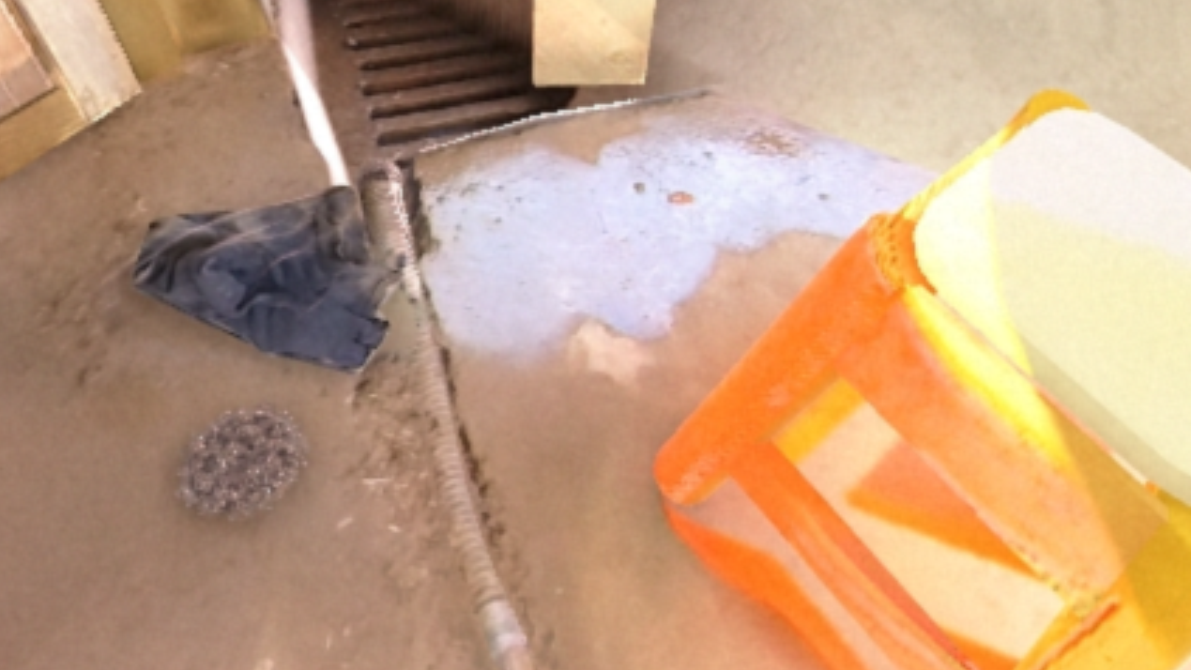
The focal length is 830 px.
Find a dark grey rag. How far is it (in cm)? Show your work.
Position in the image: (274, 282)
Edges: (149, 229), (393, 290)
Span in the image = √((393 - 149)² + (290 - 229)²) = 252 px
Real span ≈ 20.0 cm
Depth = focal length · real span / span in the image = 830 · 20.0 / 252 = 65.9 cm
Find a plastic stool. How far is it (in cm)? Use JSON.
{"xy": [1178, 268], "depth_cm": 37.8}
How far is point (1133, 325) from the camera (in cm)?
35.2
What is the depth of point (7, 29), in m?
0.637
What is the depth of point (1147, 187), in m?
0.413
